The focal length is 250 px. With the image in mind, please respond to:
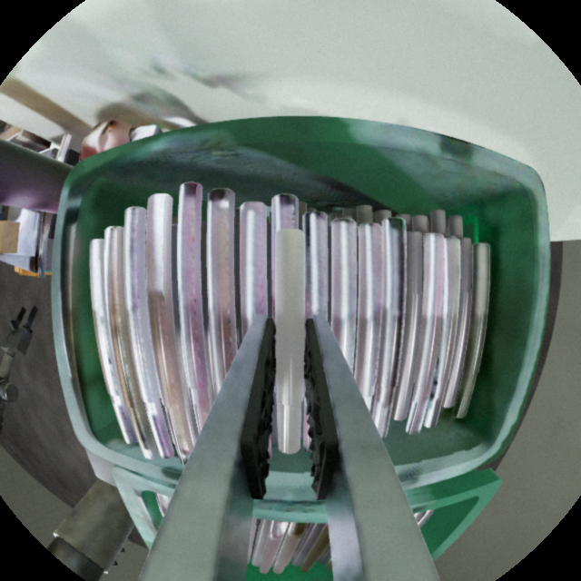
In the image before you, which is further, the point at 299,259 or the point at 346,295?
the point at 346,295

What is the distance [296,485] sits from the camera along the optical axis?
0.105 metres

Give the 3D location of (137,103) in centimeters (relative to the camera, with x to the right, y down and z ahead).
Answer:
(-12.4, -15.1, 13.0)

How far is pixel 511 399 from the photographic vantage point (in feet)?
0.319

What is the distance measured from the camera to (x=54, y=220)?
13.6 centimetres

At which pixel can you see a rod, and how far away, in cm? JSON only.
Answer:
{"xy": [290, 442], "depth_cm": 8.0}

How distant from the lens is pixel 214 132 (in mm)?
86

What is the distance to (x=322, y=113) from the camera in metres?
0.146

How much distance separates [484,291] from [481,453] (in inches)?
4.35

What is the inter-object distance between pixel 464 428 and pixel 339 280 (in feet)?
0.507

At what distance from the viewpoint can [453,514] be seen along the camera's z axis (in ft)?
0.408

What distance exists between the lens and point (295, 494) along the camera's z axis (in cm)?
10.3

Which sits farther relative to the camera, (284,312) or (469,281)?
(469,281)

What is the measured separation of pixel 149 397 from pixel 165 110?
0.688 feet

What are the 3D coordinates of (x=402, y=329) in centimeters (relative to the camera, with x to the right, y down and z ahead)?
(5.8, 2.0, 11.6)

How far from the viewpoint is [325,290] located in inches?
4.34

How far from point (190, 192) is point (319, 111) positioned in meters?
0.121

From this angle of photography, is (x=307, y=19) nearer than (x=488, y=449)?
Yes
